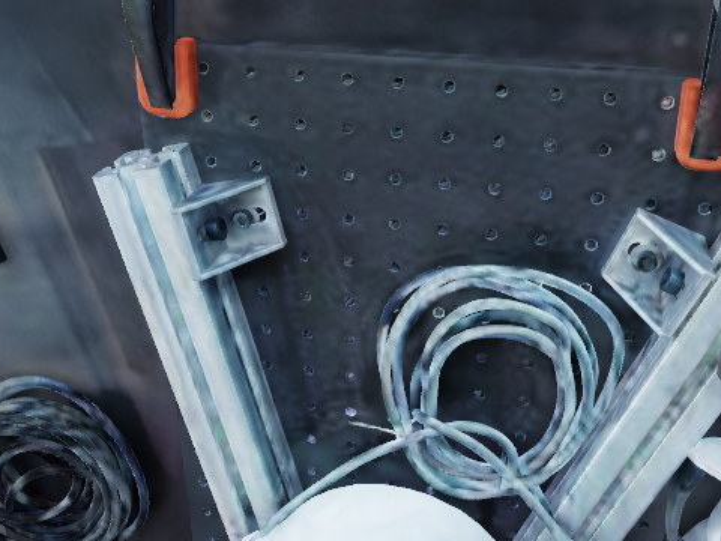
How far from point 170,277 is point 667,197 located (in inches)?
10.08

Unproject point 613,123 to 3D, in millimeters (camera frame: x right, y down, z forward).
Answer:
(119, -69, 428)

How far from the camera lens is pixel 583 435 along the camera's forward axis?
474 mm

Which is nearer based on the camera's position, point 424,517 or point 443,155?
point 443,155

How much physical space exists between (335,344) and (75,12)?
0.750ft

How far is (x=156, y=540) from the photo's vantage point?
0.668 metres

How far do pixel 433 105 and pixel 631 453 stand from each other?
20.2 centimetres

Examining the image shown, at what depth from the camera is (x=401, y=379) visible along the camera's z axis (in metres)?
0.512

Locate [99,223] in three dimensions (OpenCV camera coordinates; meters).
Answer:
(-0.155, -0.028, 0.548)

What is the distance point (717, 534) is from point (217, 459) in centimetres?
28.1

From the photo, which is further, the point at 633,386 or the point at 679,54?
the point at 633,386

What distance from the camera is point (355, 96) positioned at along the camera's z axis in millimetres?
455

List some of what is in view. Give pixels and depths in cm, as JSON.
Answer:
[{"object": "black cable coil", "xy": [69, 427], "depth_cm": 59.2}, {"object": "aluminium bars", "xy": [233, 420], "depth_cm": 52.1}, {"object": "grey cable coil", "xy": [413, 441], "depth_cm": 50.4}, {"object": "metal bracket", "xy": [238, 206], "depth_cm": 49.4}]

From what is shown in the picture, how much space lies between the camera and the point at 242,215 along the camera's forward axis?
1.604 feet

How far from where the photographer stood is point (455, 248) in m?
0.480

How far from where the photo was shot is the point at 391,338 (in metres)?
0.492

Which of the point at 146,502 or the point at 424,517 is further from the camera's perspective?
the point at 146,502

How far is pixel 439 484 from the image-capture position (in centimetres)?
52.4
